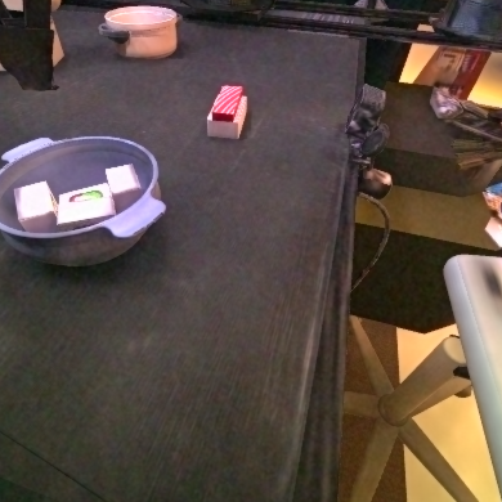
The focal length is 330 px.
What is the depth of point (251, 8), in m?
0.71
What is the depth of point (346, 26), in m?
0.70
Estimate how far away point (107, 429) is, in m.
0.17
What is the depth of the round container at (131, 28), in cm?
52.5
